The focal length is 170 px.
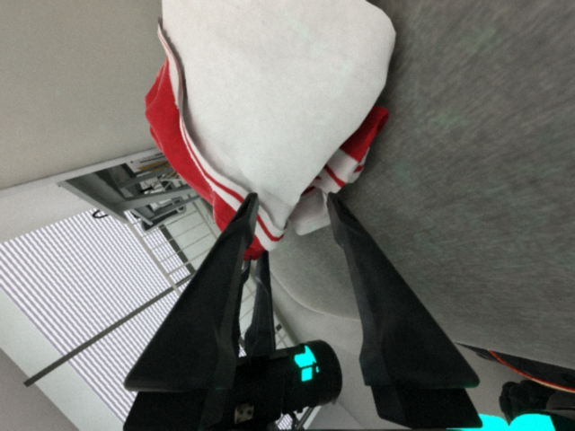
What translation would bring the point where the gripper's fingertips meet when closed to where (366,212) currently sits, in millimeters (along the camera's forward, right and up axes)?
(29, 53, -10)

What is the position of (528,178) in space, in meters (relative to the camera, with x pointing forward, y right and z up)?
(0.063, 0.089, 0.014)

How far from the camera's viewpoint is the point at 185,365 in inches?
1.49

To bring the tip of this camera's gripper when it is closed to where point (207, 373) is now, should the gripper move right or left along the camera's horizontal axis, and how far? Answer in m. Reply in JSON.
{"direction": "left", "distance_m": 0.022}

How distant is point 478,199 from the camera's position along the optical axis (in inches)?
3.00

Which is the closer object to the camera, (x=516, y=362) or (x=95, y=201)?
(x=516, y=362)

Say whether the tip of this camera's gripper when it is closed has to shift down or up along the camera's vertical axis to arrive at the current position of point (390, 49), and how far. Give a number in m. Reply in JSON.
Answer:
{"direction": "up", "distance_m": 0.050}

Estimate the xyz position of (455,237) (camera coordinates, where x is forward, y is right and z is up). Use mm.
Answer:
(92, 91, -12)

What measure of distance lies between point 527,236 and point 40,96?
0.695 meters

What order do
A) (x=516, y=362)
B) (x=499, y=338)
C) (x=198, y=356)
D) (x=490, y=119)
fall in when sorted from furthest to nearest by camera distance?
(x=516, y=362)
(x=499, y=338)
(x=490, y=119)
(x=198, y=356)

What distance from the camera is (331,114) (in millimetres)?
70

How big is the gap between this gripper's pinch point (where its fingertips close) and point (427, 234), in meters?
0.083

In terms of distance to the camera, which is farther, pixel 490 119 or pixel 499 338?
pixel 499 338

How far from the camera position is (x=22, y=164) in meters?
0.412

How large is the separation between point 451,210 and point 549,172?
31 mm

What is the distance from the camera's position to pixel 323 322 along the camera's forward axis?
5.282 ft

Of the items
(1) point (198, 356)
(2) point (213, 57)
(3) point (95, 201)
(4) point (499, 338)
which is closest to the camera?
(1) point (198, 356)

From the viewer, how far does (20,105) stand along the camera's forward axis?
333 mm

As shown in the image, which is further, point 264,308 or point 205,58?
point 264,308

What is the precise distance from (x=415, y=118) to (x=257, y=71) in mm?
74

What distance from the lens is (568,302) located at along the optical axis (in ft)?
0.252

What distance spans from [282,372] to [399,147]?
160 mm

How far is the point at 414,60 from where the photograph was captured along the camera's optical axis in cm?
6.7

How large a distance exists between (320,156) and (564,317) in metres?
0.140

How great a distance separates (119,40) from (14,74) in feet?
0.593

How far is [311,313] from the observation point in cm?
177.6

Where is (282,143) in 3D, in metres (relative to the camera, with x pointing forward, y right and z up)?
(0.077, -0.002, 0.033)
